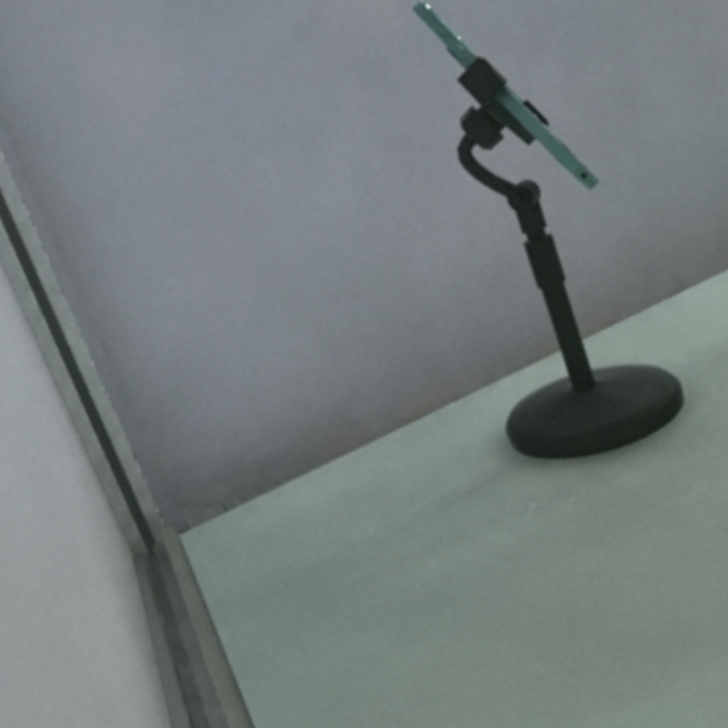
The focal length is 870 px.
In the comparison between the black phone stand at (612, 407) and pixel (63, 365), the closer to the camera is the black phone stand at (612, 407).
The range from the camera to the teal edged phone at (535, 126) is 46.9 cm.
The camera depth at pixel (87, 378) is 63.8 cm.
In the real scene, the teal edged phone at (535, 126) and pixel (46, 322) are separated by 37.5 cm, point to point.
Along the camera's viewing axis, pixel (633, 431) is 51.0 cm out.
The distance from the camera to pixel (459, 49) comes out to 49.5 cm.
Pixel (520, 110) sits 47.4 cm from the camera.
From the lens, pixel (46, 322) is about 62.8 cm away.
